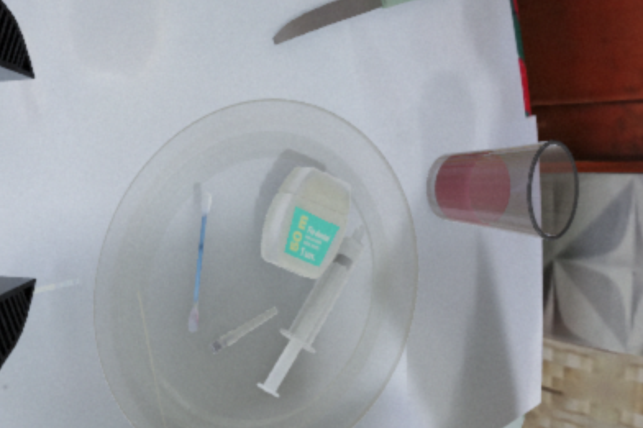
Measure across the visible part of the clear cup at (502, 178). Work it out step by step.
True size ≈ 5.7 cm
Endpoints: (502, 147), (502, 230)
Apparent size = 230 - 147 = 83 px
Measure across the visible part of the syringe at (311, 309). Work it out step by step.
True size ≈ 11.1 cm
Endpoints: (271, 393), (348, 236)
Apparent size = sqrt((348 - 271)^2 + (393 - 236)^2) = 175 px
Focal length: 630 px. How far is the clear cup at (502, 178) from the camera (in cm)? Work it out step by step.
Depth = focal length * true size / apparent size = 630 * 5.7 / 83 = 43.3 cm
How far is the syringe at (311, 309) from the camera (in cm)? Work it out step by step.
Depth = focal length * true size / apparent size = 630 * 11.1 / 175 = 40.0 cm
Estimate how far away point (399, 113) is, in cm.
45.3
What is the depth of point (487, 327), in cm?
51.8
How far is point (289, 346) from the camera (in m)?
0.378
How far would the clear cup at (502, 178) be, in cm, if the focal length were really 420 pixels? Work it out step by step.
Depth = focal length * true size / apparent size = 420 * 5.7 / 83 = 28.8 cm
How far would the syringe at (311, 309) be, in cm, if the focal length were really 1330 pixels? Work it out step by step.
Depth = focal length * true size / apparent size = 1330 * 11.1 / 175 = 84.4 cm
